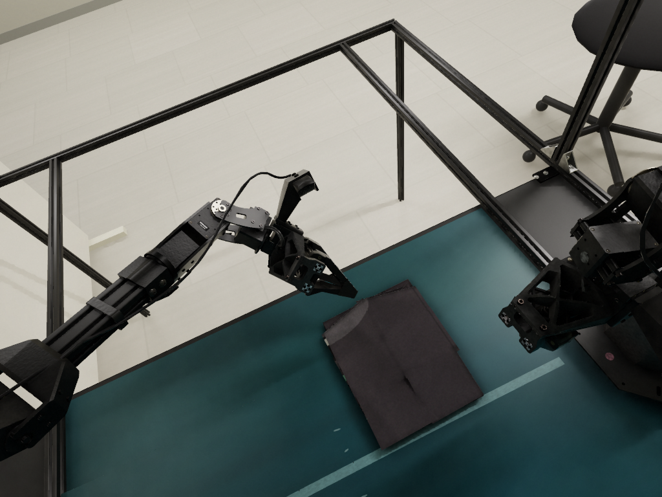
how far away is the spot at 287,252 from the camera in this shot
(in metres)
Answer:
Looks like 0.525 m.
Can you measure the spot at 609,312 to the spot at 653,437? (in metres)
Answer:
~0.306 m
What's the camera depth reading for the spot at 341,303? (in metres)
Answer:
It's about 0.677 m away.
